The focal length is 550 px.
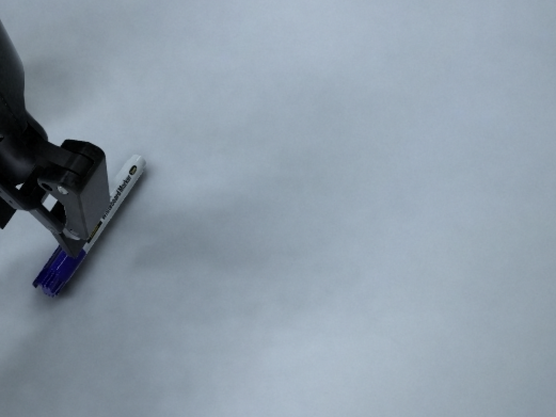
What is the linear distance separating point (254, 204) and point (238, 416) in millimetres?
162

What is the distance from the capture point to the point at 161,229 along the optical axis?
1.304 ft

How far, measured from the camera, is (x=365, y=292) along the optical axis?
14.55 inches

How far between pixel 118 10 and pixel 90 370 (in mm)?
404

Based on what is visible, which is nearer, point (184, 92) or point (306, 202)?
point (306, 202)

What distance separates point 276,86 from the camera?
1.653 ft

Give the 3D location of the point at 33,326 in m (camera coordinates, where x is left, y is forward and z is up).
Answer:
(0.161, 0.343, -0.078)

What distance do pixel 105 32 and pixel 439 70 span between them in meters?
0.327

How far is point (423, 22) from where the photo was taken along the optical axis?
1.868 feet

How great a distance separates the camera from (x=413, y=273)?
38.1cm

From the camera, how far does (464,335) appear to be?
1.156 feet

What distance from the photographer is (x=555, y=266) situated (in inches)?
15.30

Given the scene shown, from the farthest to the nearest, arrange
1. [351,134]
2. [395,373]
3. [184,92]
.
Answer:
[184,92] > [351,134] > [395,373]

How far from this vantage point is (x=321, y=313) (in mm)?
359

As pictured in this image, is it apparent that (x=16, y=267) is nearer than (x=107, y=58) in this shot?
Yes

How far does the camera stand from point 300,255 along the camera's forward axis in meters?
0.387

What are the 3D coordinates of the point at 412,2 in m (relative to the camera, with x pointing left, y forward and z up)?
(-0.136, 0.592, 0.210)

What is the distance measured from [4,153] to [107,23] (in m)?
0.359

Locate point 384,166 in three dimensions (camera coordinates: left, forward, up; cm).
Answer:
(-8.3, 44.4, 3.2)

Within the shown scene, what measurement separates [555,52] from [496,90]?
0.273ft

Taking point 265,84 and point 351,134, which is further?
point 265,84

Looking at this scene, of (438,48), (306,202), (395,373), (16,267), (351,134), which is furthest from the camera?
(438,48)

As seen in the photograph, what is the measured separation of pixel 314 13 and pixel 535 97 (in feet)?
0.739
